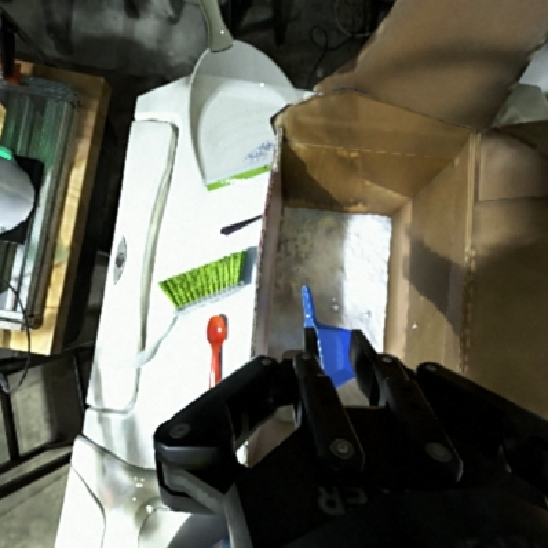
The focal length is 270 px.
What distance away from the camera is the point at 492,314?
172 mm

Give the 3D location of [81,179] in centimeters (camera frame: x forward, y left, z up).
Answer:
(65.5, 39.9, 18.3)

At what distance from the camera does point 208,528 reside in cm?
31.6

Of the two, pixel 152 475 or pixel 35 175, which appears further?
pixel 35 175

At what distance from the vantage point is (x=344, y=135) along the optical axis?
0.226 meters

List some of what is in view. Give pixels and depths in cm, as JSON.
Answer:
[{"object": "orange spoon", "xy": [212, 338], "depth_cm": 45.6}, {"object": "white appliance panel", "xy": [128, 278], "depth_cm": 52.0}, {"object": "green brush", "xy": [218, 287], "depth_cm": 44.1}]

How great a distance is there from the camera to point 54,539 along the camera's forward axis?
1221mm

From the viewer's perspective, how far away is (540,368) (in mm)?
155

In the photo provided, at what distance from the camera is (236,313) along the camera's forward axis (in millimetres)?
464

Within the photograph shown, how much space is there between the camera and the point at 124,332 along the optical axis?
0.498 m

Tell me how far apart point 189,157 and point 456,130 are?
1.393 ft

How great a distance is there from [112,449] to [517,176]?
65.5 centimetres

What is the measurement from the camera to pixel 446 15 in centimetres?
15.1

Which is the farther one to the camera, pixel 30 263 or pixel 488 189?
pixel 30 263

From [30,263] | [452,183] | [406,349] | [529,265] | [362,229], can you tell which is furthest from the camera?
[30,263]

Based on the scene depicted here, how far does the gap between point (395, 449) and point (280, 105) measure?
0.559m

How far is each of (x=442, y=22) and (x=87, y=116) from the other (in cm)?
73.4

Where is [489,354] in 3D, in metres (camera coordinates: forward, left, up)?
(0.167, -0.151, -0.059)
